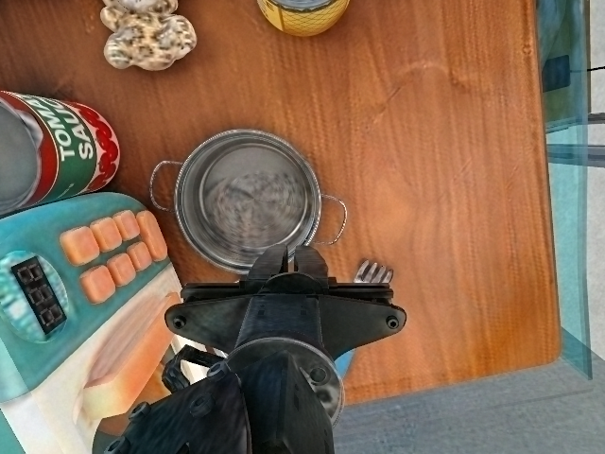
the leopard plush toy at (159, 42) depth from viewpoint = 21.6 cm
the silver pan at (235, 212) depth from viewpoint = 26.6 cm
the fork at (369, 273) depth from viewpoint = 27.5 cm
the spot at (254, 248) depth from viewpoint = 27.2 cm
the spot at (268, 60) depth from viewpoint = 24.1 cm
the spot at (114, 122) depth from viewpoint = 25.2 cm
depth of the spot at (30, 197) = 18.4 cm
